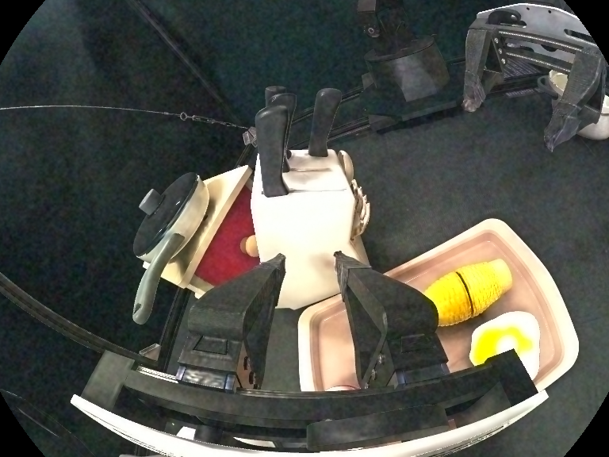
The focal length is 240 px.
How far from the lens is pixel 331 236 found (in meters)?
0.164

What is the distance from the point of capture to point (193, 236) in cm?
22.6

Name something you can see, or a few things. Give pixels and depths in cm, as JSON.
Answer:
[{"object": "dark handled knife", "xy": [326, 108], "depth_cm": 14.9}, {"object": "dark lid", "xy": [161, 205], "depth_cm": 21.6}, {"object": "yellow toy corn", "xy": [487, 286], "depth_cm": 12.3}, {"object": "frying pan", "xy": [189, 227], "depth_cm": 20.7}, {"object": "knife block", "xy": [274, 145], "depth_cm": 11.8}]

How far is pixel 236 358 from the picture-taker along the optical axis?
0.200 ft

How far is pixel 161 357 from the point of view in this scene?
29.0cm

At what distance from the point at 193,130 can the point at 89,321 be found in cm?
43.9

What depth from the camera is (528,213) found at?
154 mm

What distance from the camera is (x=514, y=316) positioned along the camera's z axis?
4.18 inches

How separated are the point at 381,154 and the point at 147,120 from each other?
1.443 ft

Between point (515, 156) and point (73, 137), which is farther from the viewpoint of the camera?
point (73, 137)

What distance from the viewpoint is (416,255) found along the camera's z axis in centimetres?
20.5

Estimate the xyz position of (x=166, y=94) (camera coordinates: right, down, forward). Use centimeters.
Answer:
(-30.9, -30.0, 40.9)

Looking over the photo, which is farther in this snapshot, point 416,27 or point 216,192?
point 416,27

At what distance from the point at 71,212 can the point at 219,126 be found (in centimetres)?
41.2

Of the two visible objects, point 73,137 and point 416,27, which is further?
point 416,27

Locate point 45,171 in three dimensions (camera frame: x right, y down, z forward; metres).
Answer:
(-0.384, -0.084, 0.194)

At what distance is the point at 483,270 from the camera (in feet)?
0.426

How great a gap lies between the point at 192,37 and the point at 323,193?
1.921ft
